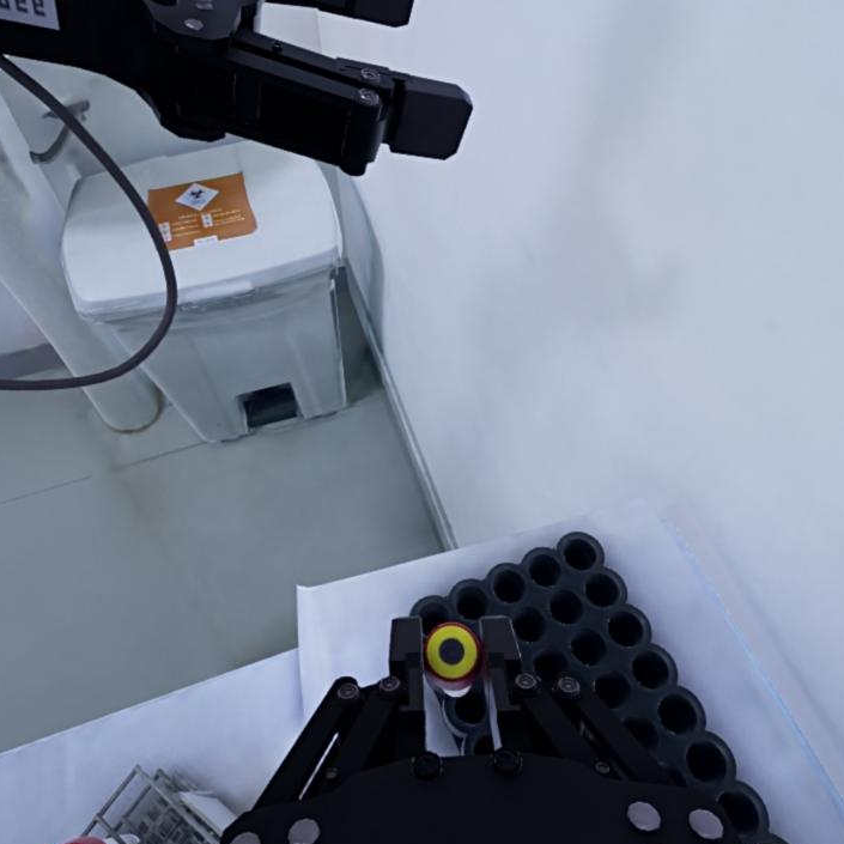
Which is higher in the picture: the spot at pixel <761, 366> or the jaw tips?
the spot at pixel <761, 366>

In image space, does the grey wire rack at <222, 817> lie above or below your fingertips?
below

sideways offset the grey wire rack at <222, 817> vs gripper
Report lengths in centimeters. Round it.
8 left

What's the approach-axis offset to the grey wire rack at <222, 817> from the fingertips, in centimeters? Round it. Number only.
2

